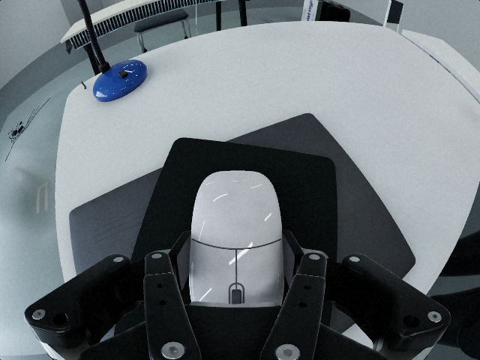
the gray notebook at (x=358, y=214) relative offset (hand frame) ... right 4.3 inches, up 0.3 inches and forward 1.3 inches
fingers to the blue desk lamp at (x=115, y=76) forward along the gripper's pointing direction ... 6.1 inches
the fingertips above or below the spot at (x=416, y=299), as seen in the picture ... above
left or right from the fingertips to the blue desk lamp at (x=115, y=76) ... left
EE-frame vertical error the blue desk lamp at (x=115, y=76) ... up 7.6 inches
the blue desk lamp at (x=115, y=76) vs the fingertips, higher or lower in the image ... higher
